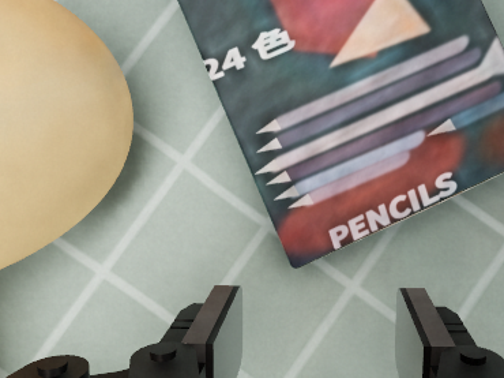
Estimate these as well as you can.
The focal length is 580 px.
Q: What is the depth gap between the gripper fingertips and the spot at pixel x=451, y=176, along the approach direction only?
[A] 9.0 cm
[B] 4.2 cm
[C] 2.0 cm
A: B
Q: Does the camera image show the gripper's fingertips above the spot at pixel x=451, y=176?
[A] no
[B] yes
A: A
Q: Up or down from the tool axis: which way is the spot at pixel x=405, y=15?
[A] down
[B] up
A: B
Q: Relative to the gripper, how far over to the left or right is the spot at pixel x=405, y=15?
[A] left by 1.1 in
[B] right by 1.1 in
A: B
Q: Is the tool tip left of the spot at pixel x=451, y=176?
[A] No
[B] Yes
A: B
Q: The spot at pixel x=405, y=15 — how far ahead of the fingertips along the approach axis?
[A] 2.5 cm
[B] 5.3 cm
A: B
